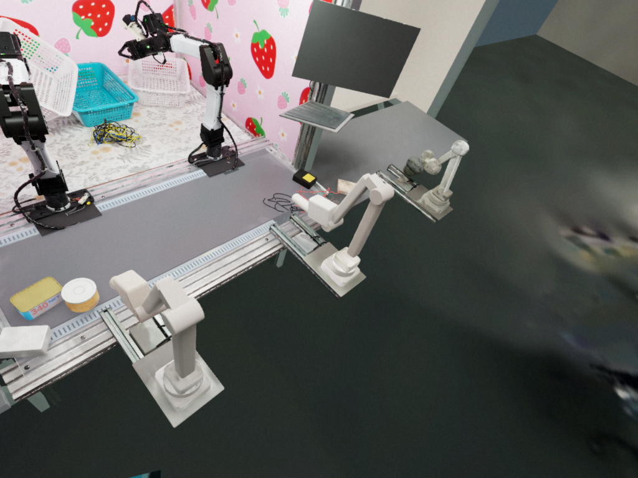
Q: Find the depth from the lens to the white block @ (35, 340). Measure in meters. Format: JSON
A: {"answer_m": 0.89}
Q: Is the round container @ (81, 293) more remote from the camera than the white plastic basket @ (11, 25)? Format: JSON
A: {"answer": false}
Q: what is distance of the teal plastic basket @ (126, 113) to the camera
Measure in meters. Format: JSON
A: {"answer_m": 1.57}
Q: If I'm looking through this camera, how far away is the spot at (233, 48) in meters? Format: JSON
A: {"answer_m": 1.66}
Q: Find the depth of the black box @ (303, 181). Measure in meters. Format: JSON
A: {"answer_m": 1.58}
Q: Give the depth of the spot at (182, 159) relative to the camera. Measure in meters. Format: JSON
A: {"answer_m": 1.53}
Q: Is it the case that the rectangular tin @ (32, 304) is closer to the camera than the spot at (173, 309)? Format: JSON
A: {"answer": false}
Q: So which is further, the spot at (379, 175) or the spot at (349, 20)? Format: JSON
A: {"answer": "spot at (379, 175)"}
